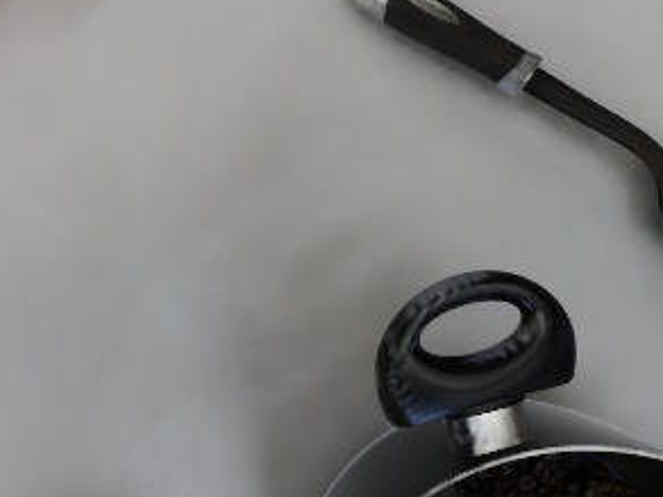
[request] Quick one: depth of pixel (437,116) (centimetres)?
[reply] 28.1 centimeters
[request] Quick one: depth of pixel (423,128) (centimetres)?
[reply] 28.0 centimeters
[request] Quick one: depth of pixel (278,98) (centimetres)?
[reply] 27.8 centimeters
